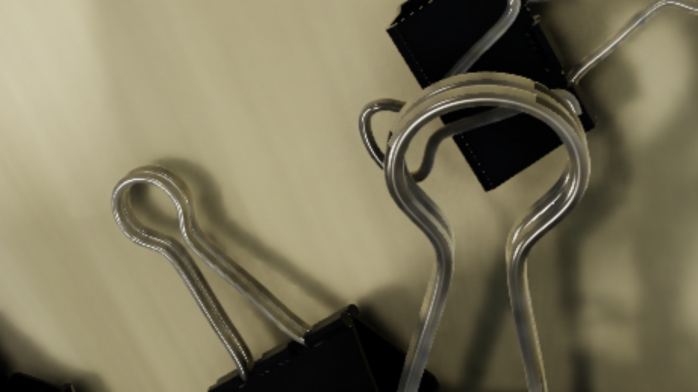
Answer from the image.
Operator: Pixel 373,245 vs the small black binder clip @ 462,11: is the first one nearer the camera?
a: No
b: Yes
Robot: a: No
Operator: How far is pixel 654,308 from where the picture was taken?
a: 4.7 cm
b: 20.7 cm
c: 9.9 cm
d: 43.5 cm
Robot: c: 9.9 cm
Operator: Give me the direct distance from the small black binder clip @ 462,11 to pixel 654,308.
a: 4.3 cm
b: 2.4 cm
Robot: a: 4.3 cm
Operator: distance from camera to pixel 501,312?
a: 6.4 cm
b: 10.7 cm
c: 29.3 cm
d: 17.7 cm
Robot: b: 10.7 cm
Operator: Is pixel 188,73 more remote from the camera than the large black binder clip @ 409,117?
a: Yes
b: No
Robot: a: Yes
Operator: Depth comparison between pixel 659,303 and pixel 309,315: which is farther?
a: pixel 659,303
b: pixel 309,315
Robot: b: pixel 309,315
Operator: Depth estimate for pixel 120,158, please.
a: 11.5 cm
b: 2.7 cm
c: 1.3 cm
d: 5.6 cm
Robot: a: 11.5 cm
